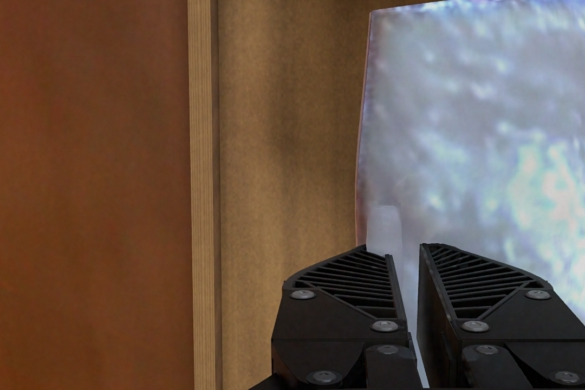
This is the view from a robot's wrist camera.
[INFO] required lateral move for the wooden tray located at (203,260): left
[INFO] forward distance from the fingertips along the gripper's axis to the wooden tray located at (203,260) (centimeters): 8.6
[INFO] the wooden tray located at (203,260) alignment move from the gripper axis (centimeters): left by 6.2, down by 1.4
